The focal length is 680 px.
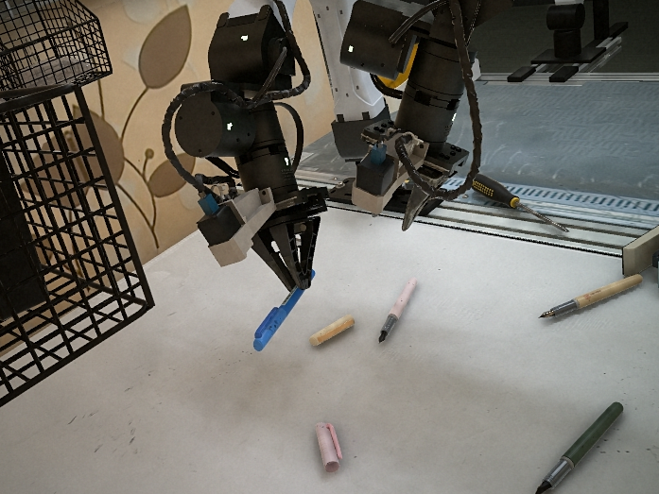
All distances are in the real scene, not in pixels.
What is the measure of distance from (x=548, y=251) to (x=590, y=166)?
0.746 ft

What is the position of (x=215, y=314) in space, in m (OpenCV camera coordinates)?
(-0.149, 0.087, 0.882)

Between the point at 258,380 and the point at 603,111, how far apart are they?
2.525 ft

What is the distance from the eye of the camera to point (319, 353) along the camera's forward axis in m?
0.758

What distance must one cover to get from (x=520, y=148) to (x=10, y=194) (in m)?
0.960

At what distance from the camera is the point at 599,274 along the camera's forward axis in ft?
2.519

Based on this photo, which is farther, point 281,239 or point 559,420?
point 281,239

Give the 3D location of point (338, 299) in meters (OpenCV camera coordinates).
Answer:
(0.012, 0.066, 0.844)

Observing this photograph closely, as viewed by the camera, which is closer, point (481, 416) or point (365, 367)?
point (481, 416)

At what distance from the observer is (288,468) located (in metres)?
0.619

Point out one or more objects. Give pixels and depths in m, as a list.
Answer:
- beige pen (580,299): 0.717 m
- pale pink pen (393,317): 0.768 m
- blue pen cap (278,315): 0.682 m
- pink pen cap (324,447): 0.613 m
- green pen (576,450): 0.551 m
- cream pen cap (318,340): 0.764 m

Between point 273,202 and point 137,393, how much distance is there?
279 millimetres

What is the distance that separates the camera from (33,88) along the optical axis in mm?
257

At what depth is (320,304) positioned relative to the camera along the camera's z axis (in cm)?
84.4

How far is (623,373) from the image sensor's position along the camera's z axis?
2.062ft

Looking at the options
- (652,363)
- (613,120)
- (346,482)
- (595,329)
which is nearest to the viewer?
(346,482)

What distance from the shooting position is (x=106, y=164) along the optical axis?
24.5 cm

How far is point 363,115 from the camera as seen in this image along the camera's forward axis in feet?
3.112
